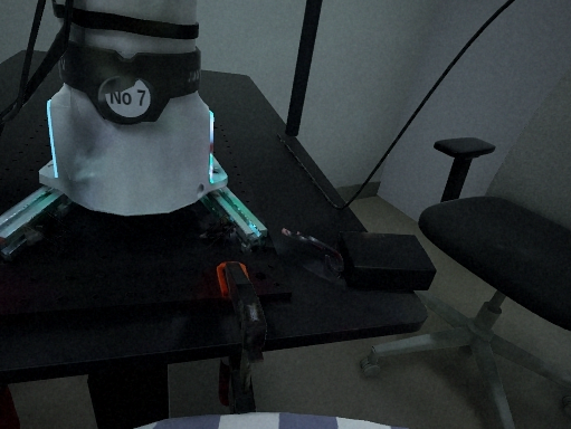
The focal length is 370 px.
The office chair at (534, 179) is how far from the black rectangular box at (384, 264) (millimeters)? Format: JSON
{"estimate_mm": 1020}
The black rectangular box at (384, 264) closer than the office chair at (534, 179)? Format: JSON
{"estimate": true}
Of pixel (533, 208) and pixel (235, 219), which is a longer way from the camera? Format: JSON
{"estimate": "pixel (533, 208)"}
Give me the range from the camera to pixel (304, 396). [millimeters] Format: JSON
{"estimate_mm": 1084}
